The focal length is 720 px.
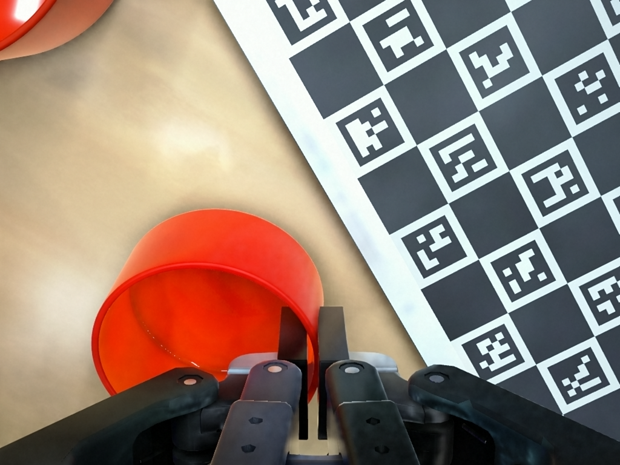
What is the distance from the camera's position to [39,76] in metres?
0.216

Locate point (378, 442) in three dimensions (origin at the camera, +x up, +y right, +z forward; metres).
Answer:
(-0.036, 0.012, 0.125)

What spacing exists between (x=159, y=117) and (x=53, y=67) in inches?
1.35

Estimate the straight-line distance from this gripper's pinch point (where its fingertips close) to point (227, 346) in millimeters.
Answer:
36

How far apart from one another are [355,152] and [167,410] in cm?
9.8

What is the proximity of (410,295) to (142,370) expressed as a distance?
85 millimetres

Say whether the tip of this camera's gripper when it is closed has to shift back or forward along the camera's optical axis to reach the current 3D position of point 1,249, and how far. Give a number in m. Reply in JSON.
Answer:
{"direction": "forward", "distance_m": 0.022}

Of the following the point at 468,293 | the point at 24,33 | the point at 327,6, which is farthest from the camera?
the point at 468,293

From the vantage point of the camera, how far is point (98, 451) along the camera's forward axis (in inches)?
5.30

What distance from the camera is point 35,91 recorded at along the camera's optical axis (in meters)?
0.217

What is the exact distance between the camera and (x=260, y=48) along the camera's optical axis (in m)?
0.205

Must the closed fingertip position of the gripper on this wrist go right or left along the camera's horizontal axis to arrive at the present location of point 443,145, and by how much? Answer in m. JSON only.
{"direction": "right", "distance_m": 0.038}

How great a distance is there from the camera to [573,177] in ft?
0.693

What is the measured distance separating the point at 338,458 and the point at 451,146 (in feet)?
0.355

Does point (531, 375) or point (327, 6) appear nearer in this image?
point (327, 6)

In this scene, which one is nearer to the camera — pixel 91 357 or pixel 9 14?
pixel 9 14

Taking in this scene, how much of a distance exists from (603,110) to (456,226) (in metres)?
0.053

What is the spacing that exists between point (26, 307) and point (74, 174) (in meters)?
0.048

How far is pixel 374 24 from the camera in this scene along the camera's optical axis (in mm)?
202

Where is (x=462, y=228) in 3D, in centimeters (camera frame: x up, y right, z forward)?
(0.1, 4.6, 21.7)

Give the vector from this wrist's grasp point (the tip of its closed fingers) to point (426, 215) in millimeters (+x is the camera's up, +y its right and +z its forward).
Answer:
(36, 34, 8)

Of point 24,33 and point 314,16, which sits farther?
point 314,16

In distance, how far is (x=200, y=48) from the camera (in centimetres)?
21.2

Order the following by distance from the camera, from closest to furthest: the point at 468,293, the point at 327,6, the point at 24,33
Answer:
the point at 24,33 < the point at 327,6 < the point at 468,293

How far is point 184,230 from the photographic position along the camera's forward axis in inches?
7.71

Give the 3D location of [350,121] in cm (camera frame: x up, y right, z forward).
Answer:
(3.2, 1.2, 20.9)

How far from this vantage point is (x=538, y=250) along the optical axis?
21.8 cm
